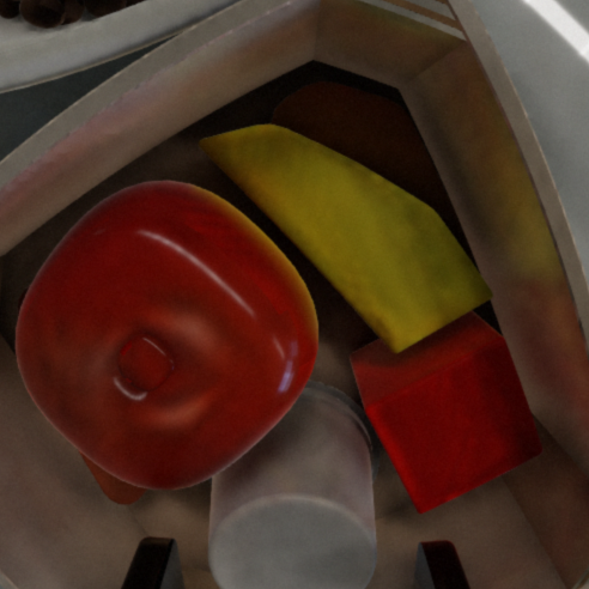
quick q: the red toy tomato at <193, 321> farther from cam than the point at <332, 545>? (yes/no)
No
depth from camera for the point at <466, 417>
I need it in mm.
105 millimetres
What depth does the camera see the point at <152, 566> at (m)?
0.083 metres
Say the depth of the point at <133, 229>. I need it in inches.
3.0 inches
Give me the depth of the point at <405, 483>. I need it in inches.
4.3 inches
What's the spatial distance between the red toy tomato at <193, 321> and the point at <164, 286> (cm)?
0.7 centimetres
